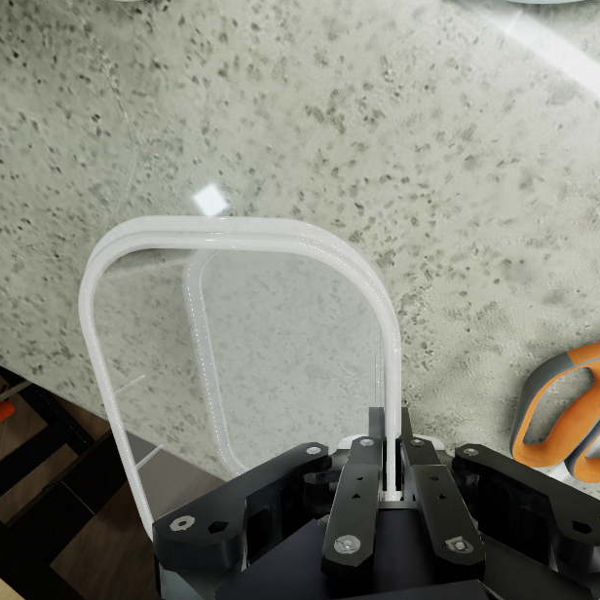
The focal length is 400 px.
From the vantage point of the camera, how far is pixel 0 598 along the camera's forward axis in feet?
1.77

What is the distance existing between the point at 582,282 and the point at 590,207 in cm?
3.6

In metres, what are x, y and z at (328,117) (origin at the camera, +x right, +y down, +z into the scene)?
(0.016, -0.083, 0.184)

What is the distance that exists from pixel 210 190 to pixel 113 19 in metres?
0.08

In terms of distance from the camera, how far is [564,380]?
19.1 cm

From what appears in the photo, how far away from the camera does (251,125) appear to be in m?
0.20

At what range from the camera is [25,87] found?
0.742 feet

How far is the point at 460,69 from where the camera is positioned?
0.524 ft

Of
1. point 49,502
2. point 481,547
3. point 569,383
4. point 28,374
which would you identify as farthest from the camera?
point 49,502

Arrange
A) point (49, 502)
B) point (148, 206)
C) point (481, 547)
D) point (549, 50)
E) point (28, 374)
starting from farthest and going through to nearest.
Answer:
1. point (49, 502)
2. point (28, 374)
3. point (148, 206)
4. point (549, 50)
5. point (481, 547)

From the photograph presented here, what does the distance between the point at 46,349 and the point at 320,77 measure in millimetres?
237

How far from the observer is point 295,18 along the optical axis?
175 mm

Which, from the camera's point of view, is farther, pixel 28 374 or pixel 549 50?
pixel 28 374

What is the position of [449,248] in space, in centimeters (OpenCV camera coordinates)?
(7.6, -2.5, 18.7)

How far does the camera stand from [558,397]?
0.640 ft

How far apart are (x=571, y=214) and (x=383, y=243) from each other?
0.09 metres

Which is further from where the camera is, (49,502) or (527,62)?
(49,502)

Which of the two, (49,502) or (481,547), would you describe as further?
(49,502)

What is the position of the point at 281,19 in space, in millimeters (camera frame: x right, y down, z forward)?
(-4, -119, 177)

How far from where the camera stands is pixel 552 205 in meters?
0.17

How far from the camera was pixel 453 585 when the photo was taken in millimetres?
59

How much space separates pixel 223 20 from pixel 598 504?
22.8 cm

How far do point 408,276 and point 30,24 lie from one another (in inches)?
8.22
